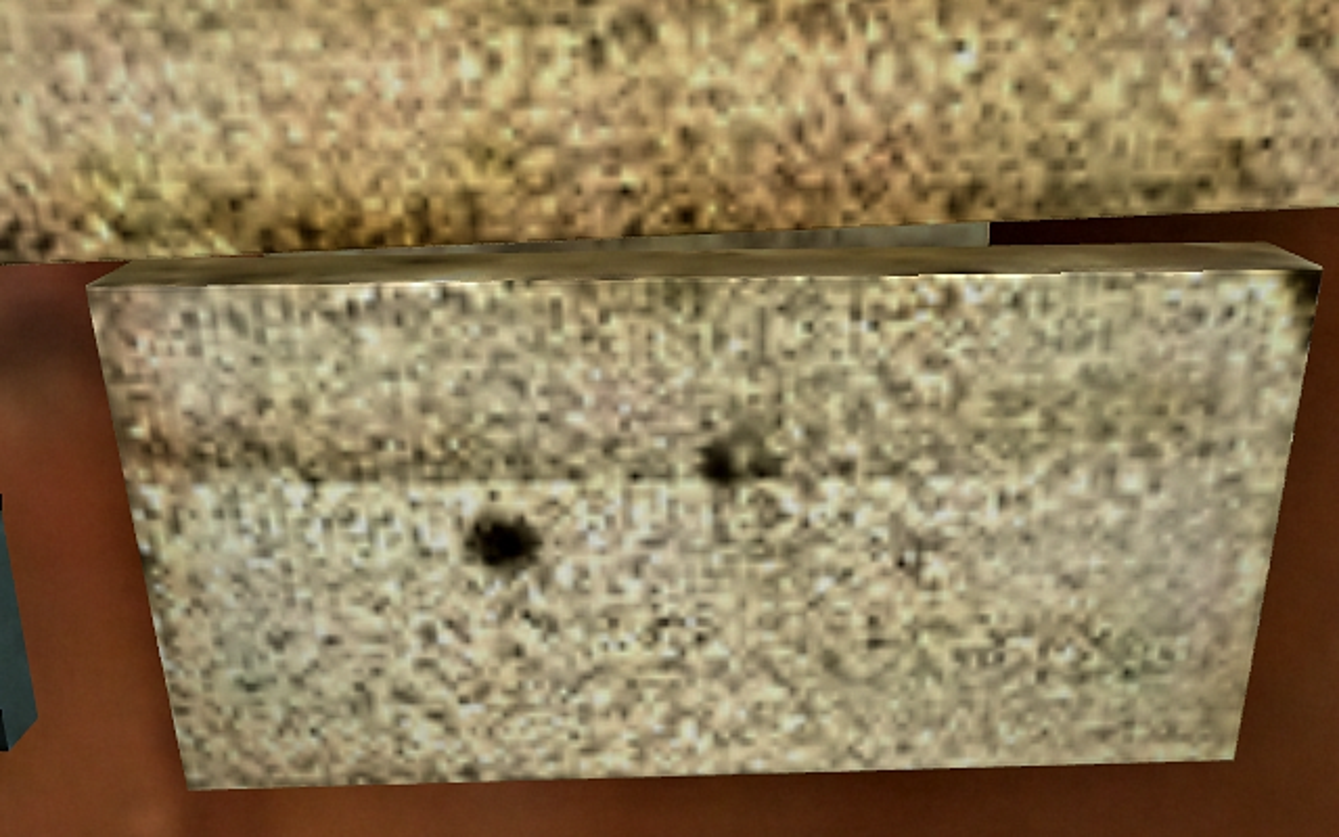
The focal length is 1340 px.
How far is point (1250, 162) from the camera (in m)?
0.076
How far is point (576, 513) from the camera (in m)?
0.083
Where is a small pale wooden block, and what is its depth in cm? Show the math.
Pixel: (902, 409)
Opposite edges: (134, 525), (1279, 505)
Size in the image = sqrt((1279 - 134)^2 + (525 - 505)^2) = 1145 px
True size: about 7.1 cm
Depth = focal length * true size / size in the image = 1340 * 7.1 / 1145 = 8.3 cm
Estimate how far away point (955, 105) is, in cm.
7.5
